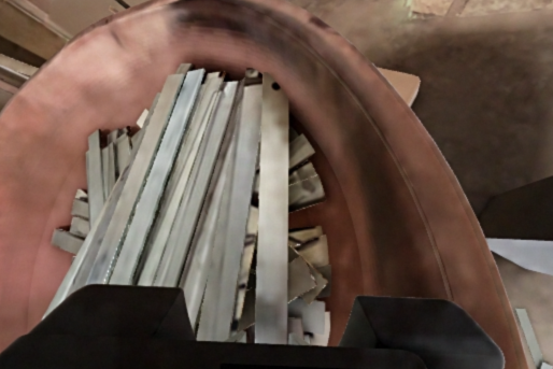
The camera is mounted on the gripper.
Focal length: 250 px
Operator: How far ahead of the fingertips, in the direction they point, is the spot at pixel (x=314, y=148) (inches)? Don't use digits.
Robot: Three inches.
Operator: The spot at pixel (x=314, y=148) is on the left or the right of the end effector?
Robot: Right.
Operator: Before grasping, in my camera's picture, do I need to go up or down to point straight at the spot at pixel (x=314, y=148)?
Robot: Up.
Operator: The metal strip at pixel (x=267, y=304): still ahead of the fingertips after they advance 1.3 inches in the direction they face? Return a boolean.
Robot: False
